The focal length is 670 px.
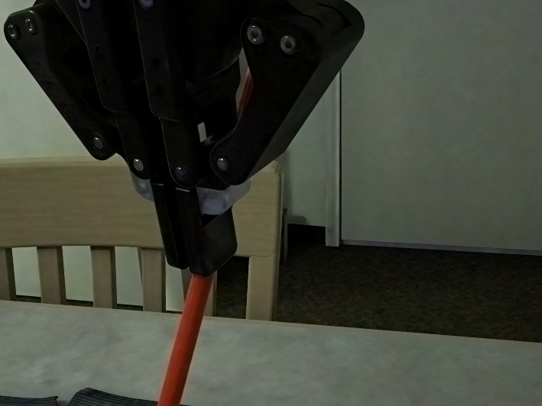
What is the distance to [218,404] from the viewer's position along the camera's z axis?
1.762 feet

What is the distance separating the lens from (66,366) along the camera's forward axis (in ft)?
1.94

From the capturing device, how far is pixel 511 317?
2.03m

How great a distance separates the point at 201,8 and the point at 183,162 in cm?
5.1

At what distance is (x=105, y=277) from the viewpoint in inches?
30.06

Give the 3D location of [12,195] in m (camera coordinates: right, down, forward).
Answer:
(-0.294, -0.008, 0.747)

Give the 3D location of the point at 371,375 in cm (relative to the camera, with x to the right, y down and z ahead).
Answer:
(8.4, 14.5, 56.8)

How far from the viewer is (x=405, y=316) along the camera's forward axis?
205.8 centimetres

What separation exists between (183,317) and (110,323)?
429 millimetres

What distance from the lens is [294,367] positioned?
580mm

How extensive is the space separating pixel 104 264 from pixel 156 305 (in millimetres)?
77

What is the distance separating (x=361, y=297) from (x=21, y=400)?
67.35 inches

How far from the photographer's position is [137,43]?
0.672ft

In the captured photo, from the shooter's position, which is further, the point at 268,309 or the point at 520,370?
the point at 268,309

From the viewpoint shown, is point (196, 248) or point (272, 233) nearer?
point (196, 248)

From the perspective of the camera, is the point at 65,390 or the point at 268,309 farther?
the point at 268,309

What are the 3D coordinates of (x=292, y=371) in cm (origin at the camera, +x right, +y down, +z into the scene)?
(1.8, 14.5, 57.5)

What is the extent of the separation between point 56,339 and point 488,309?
170.0 cm

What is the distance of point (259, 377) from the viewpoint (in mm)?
568

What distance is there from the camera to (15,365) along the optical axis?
59.4 cm

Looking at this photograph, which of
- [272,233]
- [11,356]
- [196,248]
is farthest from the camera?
[272,233]

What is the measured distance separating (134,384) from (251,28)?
450 mm

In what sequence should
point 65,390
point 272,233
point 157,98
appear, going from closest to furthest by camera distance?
1. point 157,98
2. point 65,390
3. point 272,233
